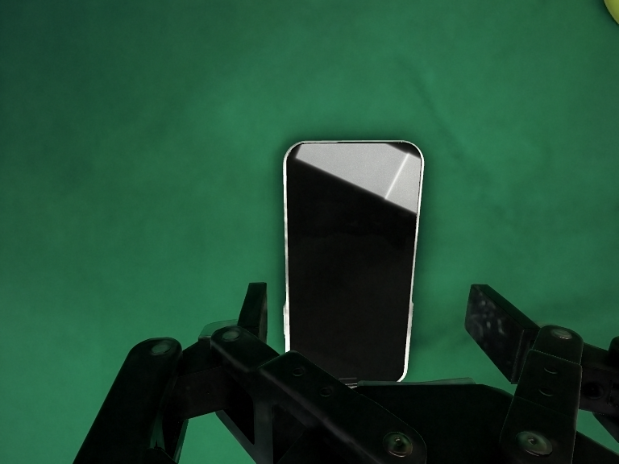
### Is the robot's tool lined up with the black smartphone at (360, 216), allowing 10 millimetres of error?
No.

### From the wrist cam's point of view, where is pixel (427, 221) relative to the gripper's aim, horizontally and vertically? Write numbers in words.
Forty-five millimetres right, then twenty millimetres up.

### In the hand cam, gripper up or down to aim squarely at pixel (60, 68)?
Up.

